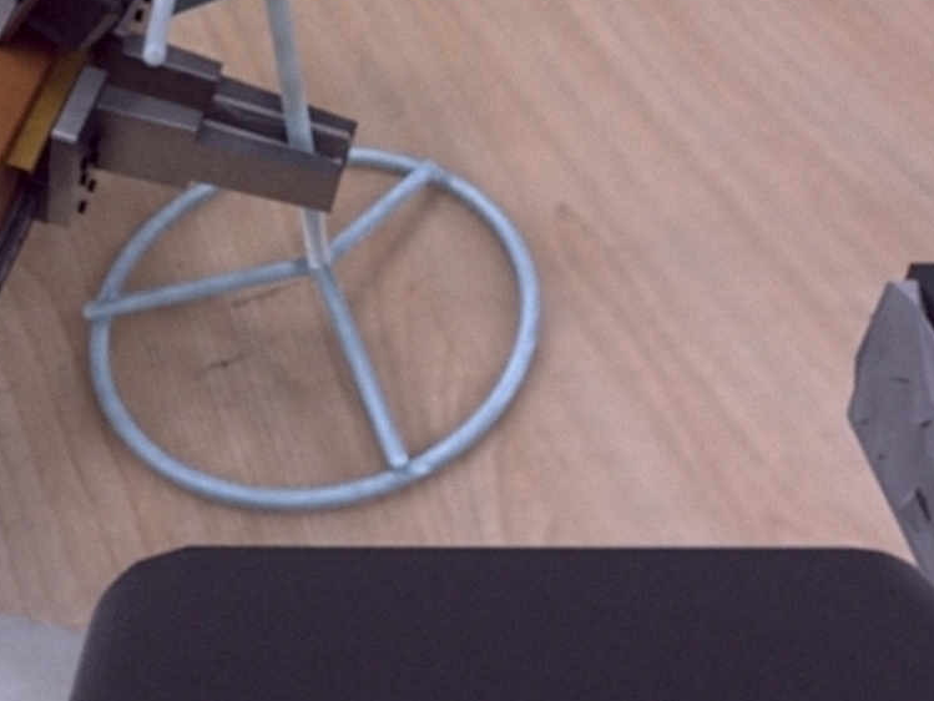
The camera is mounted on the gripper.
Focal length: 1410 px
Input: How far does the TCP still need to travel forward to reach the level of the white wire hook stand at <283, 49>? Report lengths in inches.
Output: It's 8.8 inches.
